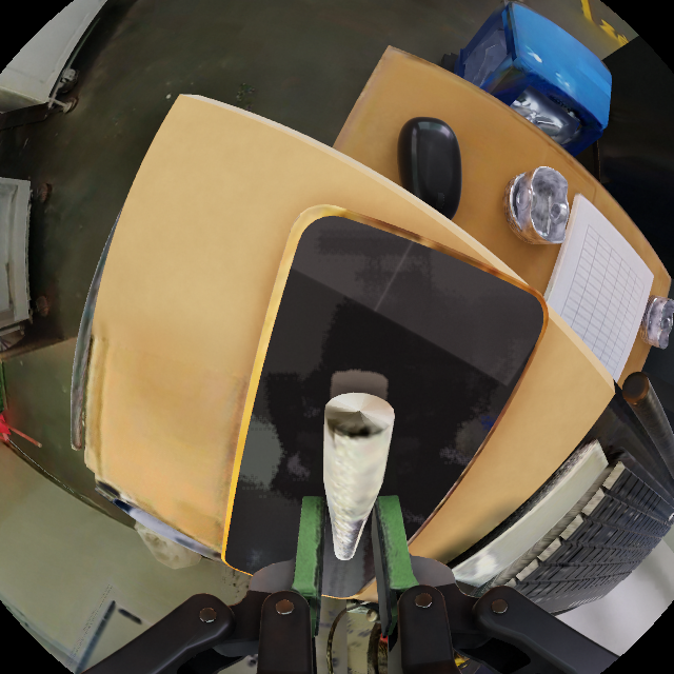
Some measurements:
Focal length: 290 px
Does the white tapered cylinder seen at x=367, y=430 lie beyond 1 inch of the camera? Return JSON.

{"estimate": true}

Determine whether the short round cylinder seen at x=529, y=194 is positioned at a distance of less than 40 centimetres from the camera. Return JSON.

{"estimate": true}

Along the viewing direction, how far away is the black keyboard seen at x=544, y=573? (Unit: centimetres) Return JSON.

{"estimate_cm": 10.8}

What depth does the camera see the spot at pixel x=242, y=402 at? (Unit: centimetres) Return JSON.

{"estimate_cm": 9.6}

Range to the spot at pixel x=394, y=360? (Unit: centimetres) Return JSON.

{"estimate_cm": 8.0}

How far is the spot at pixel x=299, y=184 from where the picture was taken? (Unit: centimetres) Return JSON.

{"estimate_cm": 7.6}

